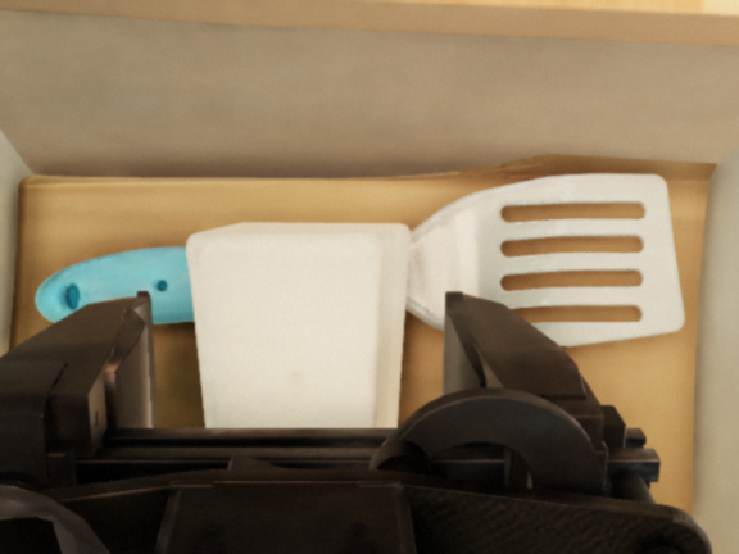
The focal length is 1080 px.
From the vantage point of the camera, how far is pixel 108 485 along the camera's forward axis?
0.128 meters

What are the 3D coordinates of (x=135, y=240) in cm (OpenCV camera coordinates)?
(-5.1, -0.8, 23.2)

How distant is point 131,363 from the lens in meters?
0.160

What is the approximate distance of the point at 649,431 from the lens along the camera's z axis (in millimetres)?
228

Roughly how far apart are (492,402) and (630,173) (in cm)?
10.6

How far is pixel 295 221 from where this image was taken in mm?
229

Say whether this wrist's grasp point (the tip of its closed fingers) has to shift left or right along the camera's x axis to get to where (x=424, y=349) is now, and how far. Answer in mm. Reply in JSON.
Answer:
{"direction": "right", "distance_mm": 24}

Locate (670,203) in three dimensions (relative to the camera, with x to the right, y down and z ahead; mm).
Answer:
(63, -15, 228)

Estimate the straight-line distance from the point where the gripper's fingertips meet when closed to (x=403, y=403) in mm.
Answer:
43

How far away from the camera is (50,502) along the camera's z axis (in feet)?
0.342

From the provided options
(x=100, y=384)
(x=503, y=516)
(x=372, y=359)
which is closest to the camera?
(x=503, y=516)

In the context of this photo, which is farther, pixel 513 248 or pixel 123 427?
pixel 513 248

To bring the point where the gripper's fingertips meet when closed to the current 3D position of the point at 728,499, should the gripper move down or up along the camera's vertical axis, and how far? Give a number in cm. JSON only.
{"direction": "down", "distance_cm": 2.8}

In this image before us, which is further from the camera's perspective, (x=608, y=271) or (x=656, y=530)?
(x=608, y=271)

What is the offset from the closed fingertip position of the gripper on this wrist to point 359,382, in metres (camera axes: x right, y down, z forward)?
(0.011, 0.004, -0.008)

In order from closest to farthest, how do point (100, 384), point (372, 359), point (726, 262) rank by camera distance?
point (100, 384) < point (372, 359) < point (726, 262)

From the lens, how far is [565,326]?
0.220m

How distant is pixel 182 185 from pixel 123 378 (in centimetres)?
8.1

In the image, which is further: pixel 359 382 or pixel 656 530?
pixel 359 382

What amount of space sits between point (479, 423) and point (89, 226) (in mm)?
126

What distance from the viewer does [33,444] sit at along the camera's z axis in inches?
5.47

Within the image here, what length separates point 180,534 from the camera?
11.6cm

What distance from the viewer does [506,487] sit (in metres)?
0.131

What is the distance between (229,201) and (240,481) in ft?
0.366

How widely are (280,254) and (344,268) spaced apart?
0.037 feet

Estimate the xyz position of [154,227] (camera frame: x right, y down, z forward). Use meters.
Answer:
(-0.046, -0.011, 0.232)

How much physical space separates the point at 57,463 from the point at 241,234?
5.7 cm
